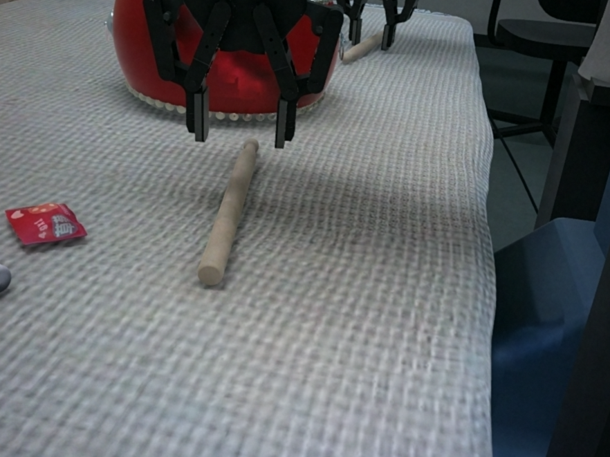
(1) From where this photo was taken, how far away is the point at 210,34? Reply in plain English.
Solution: Looks like 48.4 centimeters.
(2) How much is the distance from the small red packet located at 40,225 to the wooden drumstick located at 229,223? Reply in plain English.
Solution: Just about 12.2 centimeters.
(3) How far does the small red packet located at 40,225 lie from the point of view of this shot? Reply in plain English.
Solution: It's about 46.9 centimeters away.
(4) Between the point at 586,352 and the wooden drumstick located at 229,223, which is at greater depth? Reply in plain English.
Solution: The farther one is the point at 586,352.
